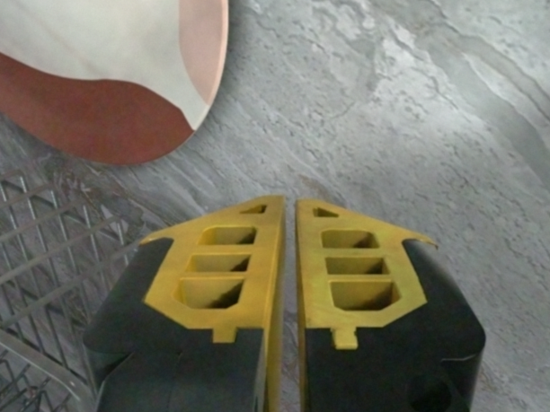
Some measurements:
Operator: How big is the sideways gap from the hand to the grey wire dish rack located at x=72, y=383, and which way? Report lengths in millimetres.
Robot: The left/right gap between the gripper fingers and the grey wire dish rack located at x=72, y=383 measures 78 millimetres to the left.
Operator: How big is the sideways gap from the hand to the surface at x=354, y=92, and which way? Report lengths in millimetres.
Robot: The left/right gap between the gripper fingers and the surface at x=354, y=92 measures 22 millimetres to the right.
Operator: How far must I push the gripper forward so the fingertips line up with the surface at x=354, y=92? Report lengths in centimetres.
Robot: The surface at x=354, y=92 lies ahead of the gripper tips, along the gripper axis, by 9.0 centimetres.
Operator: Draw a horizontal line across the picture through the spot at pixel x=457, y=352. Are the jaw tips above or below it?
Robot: The jaw tips appear above the spot at pixel x=457, y=352 in the picture.
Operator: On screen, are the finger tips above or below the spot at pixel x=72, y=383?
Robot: The finger tips appear above the spot at pixel x=72, y=383 in the shot.
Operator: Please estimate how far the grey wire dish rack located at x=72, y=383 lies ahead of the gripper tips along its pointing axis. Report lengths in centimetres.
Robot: In the gripper's forward direction, the gap from the tips to the grey wire dish rack located at x=72, y=383 measures 2.5 centimetres.
